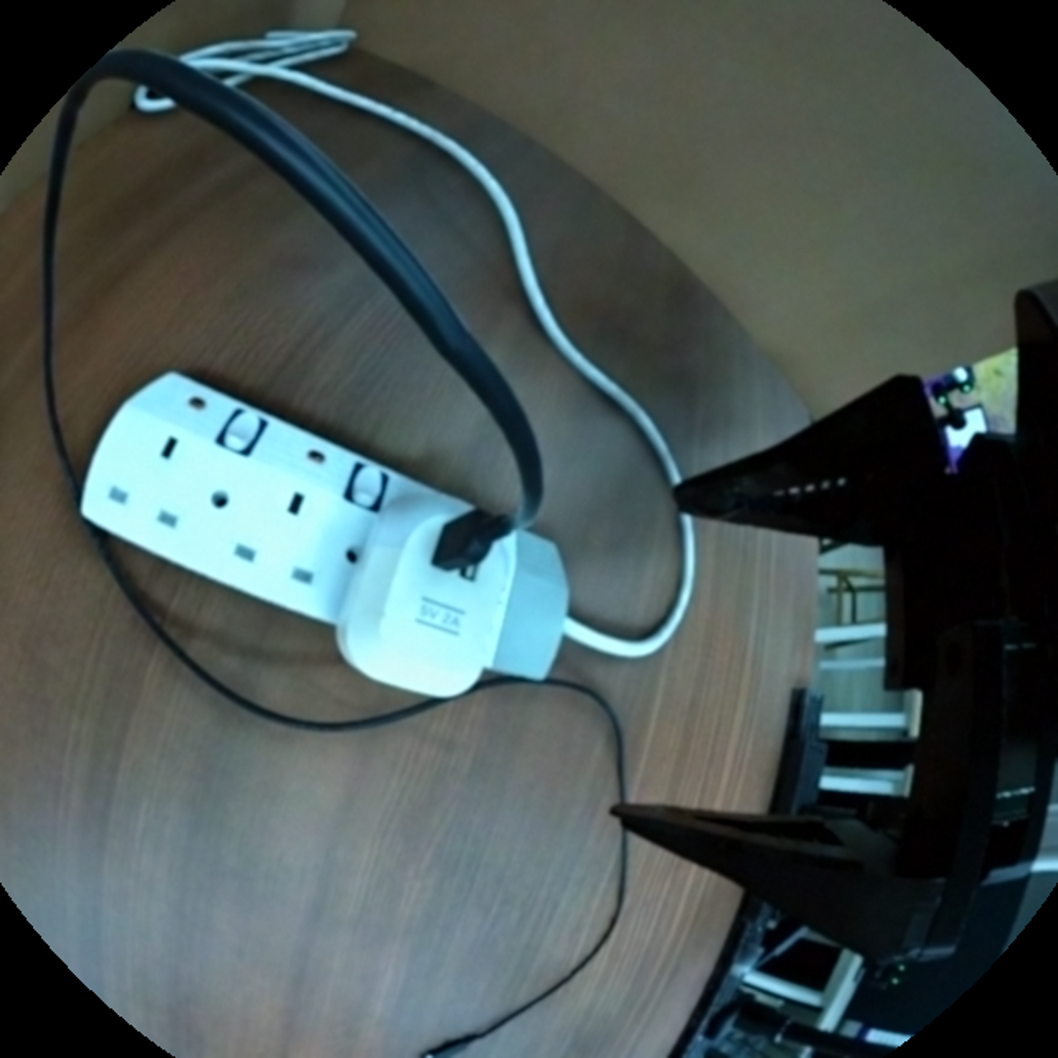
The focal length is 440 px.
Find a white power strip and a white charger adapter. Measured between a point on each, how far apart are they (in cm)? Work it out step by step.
White power strip: pixel (298, 548), depth ≈ 14.0 cm
White charger adapter: pixel (392, 624), depth ≈ 12.2 cm
Gap across the image ≈ 4.7 cm
Depth gap = 14.0 − 12.2 = 1.8 cm
Distance = √(gap across the image² + depth gap²) = √(4.7² + 1.8²) = 5.0 cm
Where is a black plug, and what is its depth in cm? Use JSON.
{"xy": [476, 536], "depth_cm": 10.9}
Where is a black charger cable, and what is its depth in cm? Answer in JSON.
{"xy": [324, 195], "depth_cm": 2.3}
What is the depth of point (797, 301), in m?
0.402
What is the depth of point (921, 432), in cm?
7.0
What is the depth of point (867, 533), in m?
0.114
